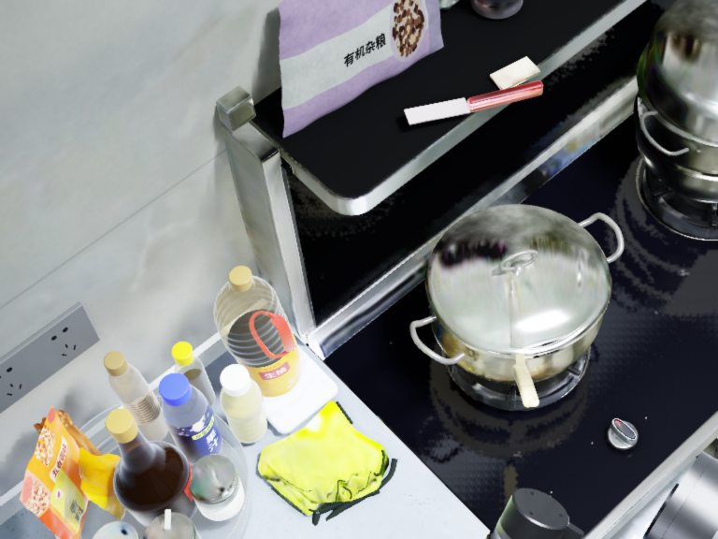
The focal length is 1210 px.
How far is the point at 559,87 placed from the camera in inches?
73.16

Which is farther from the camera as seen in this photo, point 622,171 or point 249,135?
point 622,171

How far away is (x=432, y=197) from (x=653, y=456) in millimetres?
489

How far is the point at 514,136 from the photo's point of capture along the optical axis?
6.102 feet

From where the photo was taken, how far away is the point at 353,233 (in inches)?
67.20

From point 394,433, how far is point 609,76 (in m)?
0.68

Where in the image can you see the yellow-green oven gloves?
(337, 475)

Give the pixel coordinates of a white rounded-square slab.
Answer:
(295, 409)

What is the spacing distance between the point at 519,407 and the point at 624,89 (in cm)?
61.0

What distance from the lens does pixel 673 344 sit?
1.80 m

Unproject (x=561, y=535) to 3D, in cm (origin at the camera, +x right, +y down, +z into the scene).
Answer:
(22.2, 29.1, 132.7)

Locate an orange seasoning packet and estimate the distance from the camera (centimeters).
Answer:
[50,475], 157.2 centimeters

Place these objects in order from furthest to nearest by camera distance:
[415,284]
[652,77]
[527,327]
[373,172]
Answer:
[415,284]
[652,77]
[527,327]
[373,172]

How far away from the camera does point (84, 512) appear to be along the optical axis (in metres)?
1.68

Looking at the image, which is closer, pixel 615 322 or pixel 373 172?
pixel 373 172

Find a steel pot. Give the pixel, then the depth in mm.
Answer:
(486,362), 1660 mm

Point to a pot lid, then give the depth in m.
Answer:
(519,295), 1.635 m

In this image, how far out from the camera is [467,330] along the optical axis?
1632 mm

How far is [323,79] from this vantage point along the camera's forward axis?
1.45m

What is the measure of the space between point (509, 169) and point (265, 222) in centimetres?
49.7

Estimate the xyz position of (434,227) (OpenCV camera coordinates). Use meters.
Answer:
(0.116, -0.064, 1.873)

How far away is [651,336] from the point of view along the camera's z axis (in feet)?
5.93
